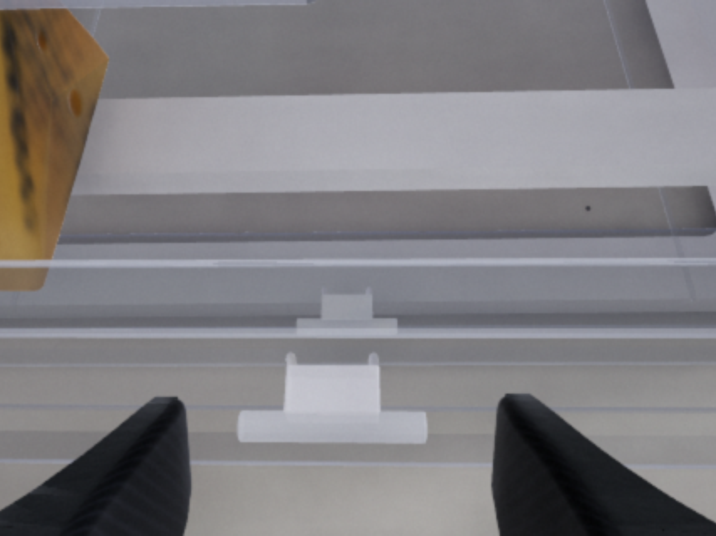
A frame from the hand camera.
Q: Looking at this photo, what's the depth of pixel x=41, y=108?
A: approx. 13.6 centimeters
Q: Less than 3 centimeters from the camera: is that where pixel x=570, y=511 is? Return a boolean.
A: false
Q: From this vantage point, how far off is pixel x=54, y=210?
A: approx. 14.1 centimeters
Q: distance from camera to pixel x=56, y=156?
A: approx. 14.2 centimeters
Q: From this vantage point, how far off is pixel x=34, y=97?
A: approx. 13.3 centimeters
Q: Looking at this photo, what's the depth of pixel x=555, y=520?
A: approx. 8.5 centimeters
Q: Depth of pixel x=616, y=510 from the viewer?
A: approx. 7.6 centimeters
